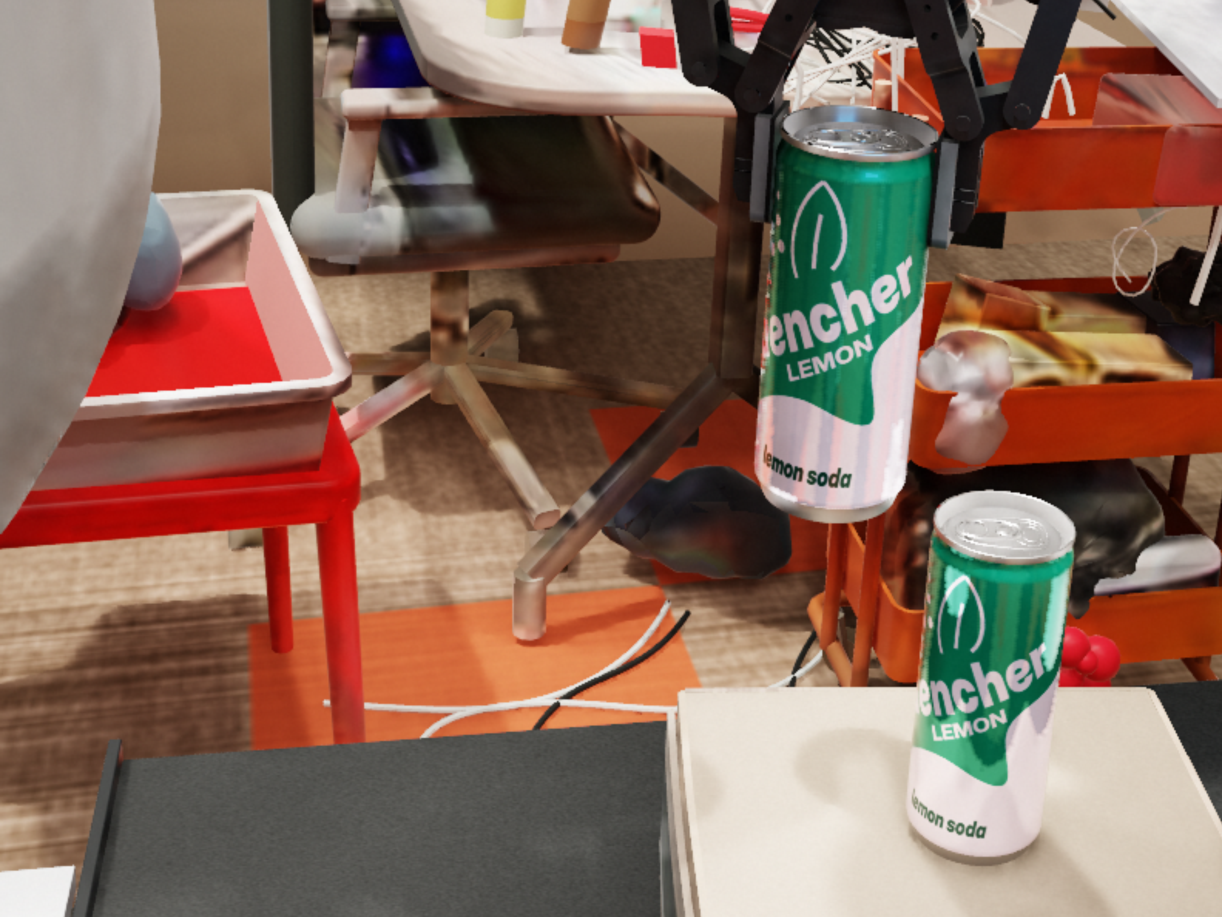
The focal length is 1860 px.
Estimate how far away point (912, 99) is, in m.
1.81
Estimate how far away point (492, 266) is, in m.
2.35
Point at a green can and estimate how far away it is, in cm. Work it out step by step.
Pixel: (838, 337)
Endpoints: (823, 521), (861, 106)
Size in pixels = √((861 − 823)² + (521 − 106)²) = 417 px
Physical size ≈ 13.9 cm
Distance = focal length × physical size ÷ size in pixels = 1860 × 13.9 ÷ 417 = 62.0 cm
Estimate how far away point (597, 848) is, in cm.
84.0
